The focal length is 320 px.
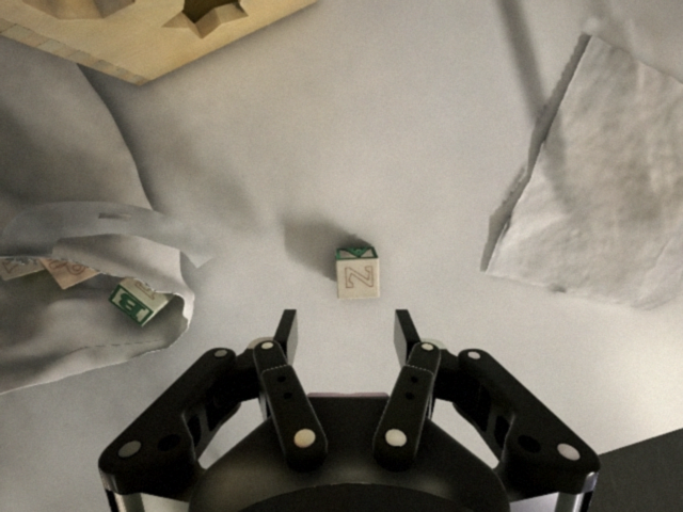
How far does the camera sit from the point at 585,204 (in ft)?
0.789

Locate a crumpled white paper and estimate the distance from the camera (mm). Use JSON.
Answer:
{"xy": [571, 209], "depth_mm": 241}

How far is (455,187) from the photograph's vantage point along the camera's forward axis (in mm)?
238

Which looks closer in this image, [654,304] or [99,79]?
[99,79]

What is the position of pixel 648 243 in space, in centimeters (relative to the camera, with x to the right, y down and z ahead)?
(23.9, -1.0, 25.0)

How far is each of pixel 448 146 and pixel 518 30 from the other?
0.081m

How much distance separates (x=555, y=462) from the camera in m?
0.087

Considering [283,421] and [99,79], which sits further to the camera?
[99,79]

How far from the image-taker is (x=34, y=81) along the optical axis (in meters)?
0.178

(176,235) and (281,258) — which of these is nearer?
(176,235)

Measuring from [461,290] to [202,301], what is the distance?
0.697 ft

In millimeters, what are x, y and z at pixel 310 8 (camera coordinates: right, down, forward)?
(-20, -158, 204)

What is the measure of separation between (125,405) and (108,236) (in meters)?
0.188

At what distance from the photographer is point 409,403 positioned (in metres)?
0.103

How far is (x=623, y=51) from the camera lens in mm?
210

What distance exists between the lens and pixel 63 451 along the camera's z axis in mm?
307

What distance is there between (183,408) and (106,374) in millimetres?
239

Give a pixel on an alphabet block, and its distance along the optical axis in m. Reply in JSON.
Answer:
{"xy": [363, 264], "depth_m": 0.222}

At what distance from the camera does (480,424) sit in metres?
0.129
